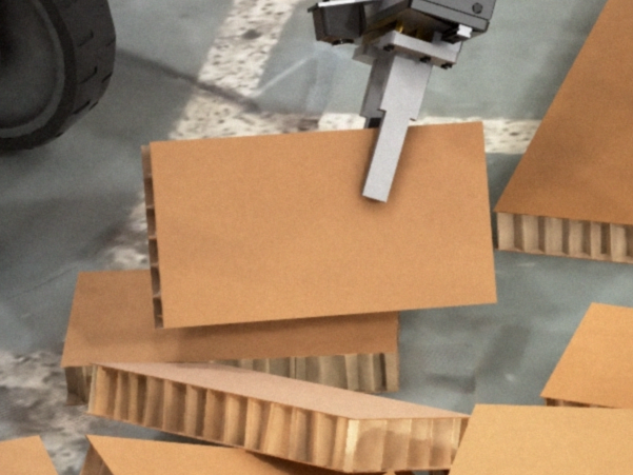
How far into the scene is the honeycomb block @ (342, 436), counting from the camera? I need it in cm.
145
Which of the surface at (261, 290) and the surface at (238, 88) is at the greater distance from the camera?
surface at (238, 88)
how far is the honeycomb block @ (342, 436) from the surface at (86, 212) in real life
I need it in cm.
43
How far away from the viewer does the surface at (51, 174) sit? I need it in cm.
188
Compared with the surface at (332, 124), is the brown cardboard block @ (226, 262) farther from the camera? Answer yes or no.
No
